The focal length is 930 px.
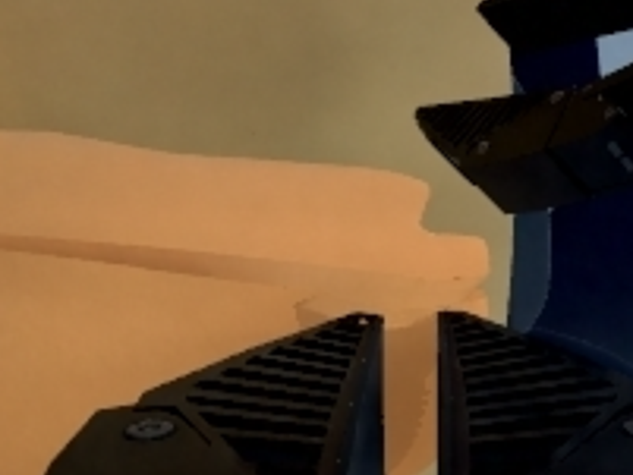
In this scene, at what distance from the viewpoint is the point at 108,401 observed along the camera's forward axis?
16.4cm

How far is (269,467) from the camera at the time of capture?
9.1 cm

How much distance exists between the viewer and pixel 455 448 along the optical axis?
93 mm

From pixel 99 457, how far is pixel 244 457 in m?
0.01

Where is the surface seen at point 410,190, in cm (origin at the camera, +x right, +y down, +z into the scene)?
(2.1, -1.1, 20.2)

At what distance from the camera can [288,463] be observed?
0.09 m

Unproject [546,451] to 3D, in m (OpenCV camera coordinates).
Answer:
(0.024, 0.022, 0.094)

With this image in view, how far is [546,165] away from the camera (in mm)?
265

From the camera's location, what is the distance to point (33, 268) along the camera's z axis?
16.8 cm

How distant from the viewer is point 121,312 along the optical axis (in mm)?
161

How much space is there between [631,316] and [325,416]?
98.6 centimetres

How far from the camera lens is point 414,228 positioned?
6.50 inches

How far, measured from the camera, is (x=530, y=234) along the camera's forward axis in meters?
0.78

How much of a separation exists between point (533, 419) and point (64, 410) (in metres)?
0.10

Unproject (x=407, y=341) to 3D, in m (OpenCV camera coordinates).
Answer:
(0.014, 0.015, 0.142)
